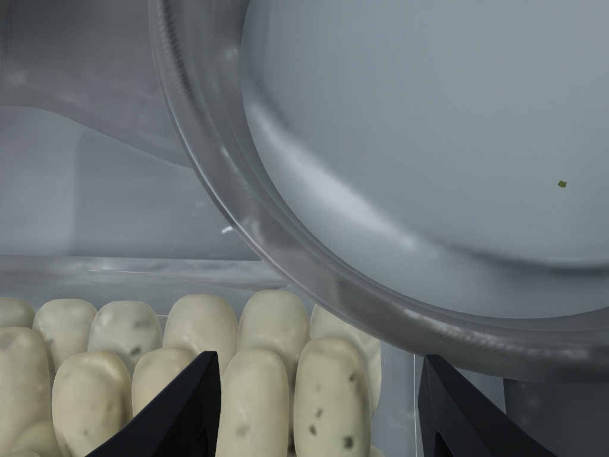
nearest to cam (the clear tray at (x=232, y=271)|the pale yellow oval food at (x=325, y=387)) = the pale yellow oval food
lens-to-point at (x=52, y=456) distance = 202 mm
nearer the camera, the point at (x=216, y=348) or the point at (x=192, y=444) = the point at (x=192, y=444)
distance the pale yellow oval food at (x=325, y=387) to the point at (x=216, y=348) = 53 mm
